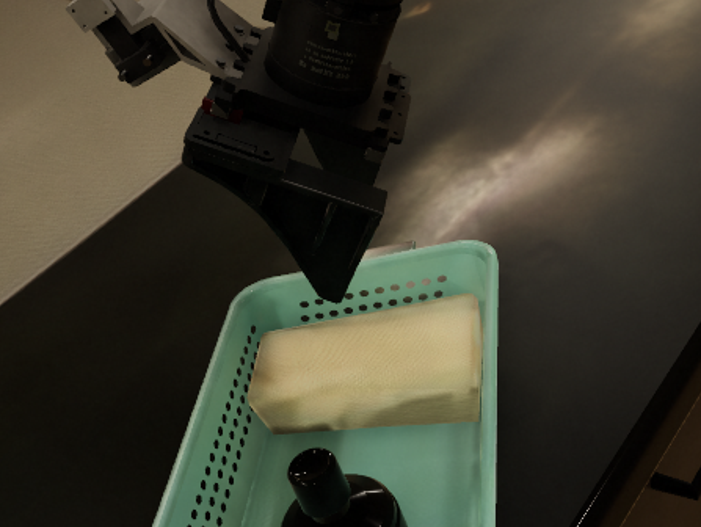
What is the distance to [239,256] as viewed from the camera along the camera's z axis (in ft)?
2.818

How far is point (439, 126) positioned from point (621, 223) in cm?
25.4

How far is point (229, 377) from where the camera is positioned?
2.105ft

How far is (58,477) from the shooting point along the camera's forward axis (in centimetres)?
69.2

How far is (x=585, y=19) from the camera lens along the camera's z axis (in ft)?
3.374

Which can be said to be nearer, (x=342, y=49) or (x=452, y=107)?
(x=342, y=49)

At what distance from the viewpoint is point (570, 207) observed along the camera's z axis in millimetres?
765

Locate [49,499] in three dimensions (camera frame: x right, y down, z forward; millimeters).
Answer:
(-194, 152, 676)

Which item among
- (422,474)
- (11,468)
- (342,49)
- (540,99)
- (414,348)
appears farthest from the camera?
(540,99)

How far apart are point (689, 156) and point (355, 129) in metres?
0.359

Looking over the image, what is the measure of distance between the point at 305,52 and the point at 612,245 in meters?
0.302

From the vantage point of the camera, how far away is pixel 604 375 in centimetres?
60.9

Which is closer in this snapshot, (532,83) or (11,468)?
(11,468)

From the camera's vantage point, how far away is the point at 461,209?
81.0cm

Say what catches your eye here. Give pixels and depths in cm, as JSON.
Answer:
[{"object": "black dispenser lid", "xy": [347, 524], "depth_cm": 52.6}, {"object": "mint-green plastic basket", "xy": [455, 493], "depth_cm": 56.5}]

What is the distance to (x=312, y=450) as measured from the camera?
52.9 centimetres

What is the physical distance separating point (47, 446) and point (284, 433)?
7.32 inches

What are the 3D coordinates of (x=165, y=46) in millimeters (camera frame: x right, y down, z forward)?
(-93, -110, 528)
